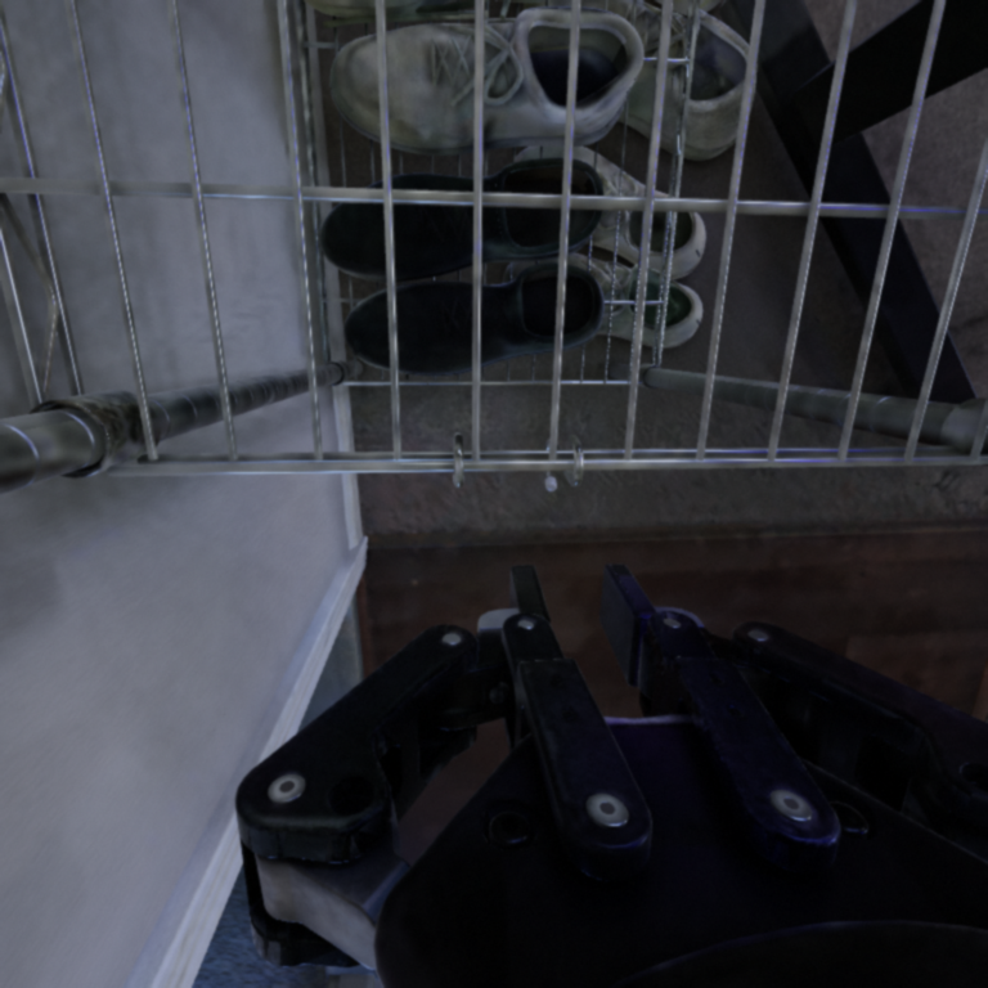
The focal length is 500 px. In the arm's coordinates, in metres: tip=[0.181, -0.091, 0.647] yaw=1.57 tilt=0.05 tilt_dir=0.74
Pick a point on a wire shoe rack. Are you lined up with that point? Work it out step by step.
Wire shoe rack: at (81, 440)
Where the gripper would land: (479, 400)
Error right in the picture ~ -0.163 m
Error up in the picture ~ 0.048 m (measured parallel to the ground, though from here the point appears below the landing spot)
Picture right, in the arm's axes = (cos(yaw), sin(yaw)) = (cos(1.57), sin(1.57)) = (0.001, 1.000)
Picture up, in the arm's axes = (-sin(yaw), cos(yaw)) = (-1.000, 0.001)
Move = error right * picture right + error up * picture up = -0.163 * (0.001, 1.000) + 0.048 * (-1.000, 0.001) = (-0.048, -0.163) m
Goal = tip + move = (0.181, -0.091) + (-0.048, -0.163) = (0.133, -0.254) m
Length of the move = sqrt((-0.048)**2 + (-0.163)**2) = 0.170 m
Lined up (within 0.02 m)? 0.170 >= 0.02, so no
